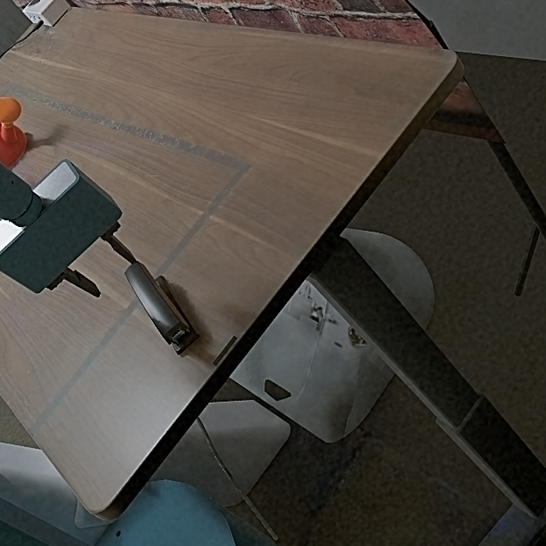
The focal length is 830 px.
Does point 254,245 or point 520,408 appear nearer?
point 254,245

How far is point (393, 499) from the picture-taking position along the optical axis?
5.838 ft

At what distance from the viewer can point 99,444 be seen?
1037mm

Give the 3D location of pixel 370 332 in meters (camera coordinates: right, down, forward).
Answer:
(0.133, 0.082, 1.153)

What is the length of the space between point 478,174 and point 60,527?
4.392ft

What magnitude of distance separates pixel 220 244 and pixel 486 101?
1.440 meters

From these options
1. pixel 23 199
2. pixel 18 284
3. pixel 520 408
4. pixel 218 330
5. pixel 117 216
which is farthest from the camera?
pixel 520 408

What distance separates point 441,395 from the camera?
1.285 m

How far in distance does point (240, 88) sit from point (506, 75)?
1.248 metres

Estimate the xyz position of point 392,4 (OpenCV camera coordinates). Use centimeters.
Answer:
(15.6, -35.3, 109.5)

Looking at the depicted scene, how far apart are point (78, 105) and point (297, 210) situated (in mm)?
794

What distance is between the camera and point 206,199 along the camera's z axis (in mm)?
1223

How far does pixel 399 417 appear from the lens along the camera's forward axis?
189.0 centimetres

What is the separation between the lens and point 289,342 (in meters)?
2.131

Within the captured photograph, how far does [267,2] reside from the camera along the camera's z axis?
4.463 feet

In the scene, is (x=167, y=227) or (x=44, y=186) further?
(x=167, y=227)

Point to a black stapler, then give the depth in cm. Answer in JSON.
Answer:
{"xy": [150, 291], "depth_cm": 107.3}

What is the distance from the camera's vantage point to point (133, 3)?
1766 millimetres

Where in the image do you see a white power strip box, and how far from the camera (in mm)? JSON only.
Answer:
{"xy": [47, 8], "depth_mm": 2054}
